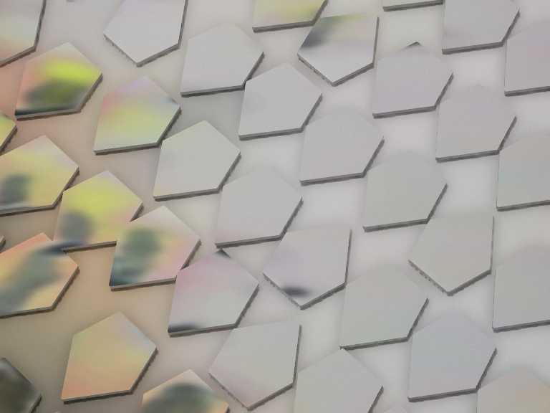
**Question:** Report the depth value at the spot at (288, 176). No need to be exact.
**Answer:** 85 cm

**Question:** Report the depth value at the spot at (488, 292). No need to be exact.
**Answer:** 82 cm

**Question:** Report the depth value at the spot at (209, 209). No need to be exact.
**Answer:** 84 cm

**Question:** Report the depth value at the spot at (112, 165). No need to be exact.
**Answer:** 85 cm

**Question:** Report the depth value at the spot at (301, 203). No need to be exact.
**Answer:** 84 cm

